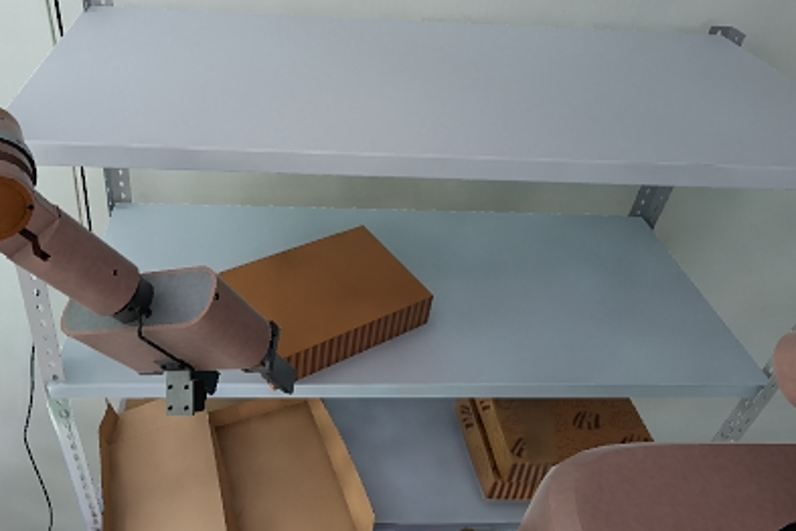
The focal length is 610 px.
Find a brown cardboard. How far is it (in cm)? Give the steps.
Pixel: (237, 475)
Edges: (223, 427), (243, 508)
Size in the image = sqrt((243 - 223)**2 + (508 - 427)**2) = 83 px
Physical size ~ 14.9 cm
Distance = focal length * physical size / size in the image = 610 * 14.9 / 83 = 109.5 cm
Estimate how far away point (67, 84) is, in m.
0.712
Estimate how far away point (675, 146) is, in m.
0.674
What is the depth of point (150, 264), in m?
1.001
